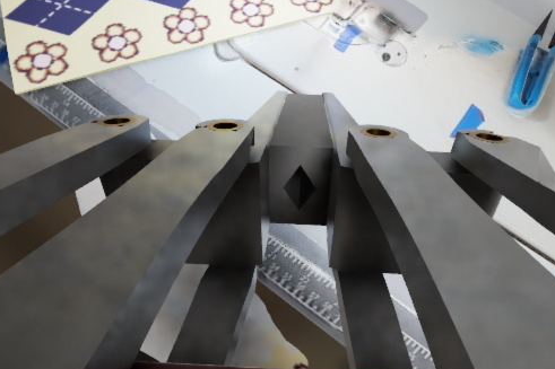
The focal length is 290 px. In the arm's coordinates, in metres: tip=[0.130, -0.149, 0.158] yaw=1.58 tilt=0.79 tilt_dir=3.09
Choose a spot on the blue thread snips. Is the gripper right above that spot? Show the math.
Blue thread snips: pixel (534, 69)
Spot straight below the gripper: (293, 182)
Gap right in the image ≈ 0.178 m
Gap up in the image ≈ 0.101 m
Image right, in the arm's axes = (cos(yaw), sin(yaw)) = (cos(1.58), sin(1.58)) = (-0.009, 1.000)
Image up, in the arm's axes = (-sin(yaw), cos(yaw)) = (-1.000, -0.009)
Move = gap right * image right + gap up * image up = 0.178 * (-0.009, 1.000) + 0.101 * (-1.000, -0.009) = (-0.103, 0.177) m
Target = tip + move = (0.130, -0.149) + (-0.103, 0.177) = (0.027, 0.028) m
Distance to move = sqrt((-0.103)^2 + 0.177^2) = 0.205 m
Lined up (within 0.02 m)? 0.205 >= 0.02, so no
